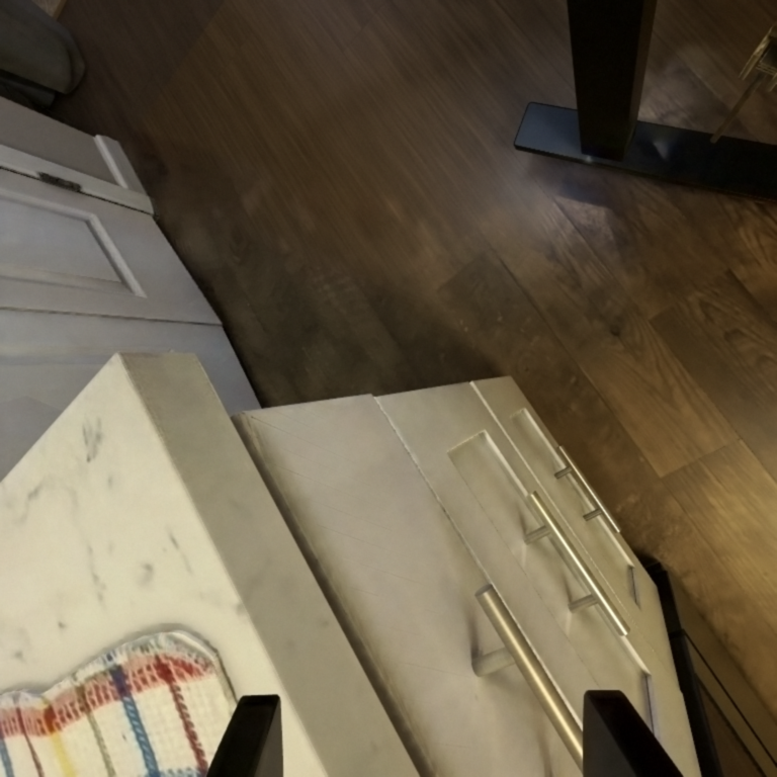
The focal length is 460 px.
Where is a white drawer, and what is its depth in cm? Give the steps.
Position in the image: (612, 566)
Endpoints: (492, 378), (667, 634)
Size in the image = sqrt((667 - 492)^2 + (634 - 378)^2) = 310 px
Actual size: about 44.9 cm
Depth = focal length * actual size / size in the image = 460 * 44.9 / 310 = 66.6 cm
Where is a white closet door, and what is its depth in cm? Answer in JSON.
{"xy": [94, 235], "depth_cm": 117.2}
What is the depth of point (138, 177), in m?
1.472
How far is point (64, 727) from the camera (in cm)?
20.2
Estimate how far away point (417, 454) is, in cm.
37.5
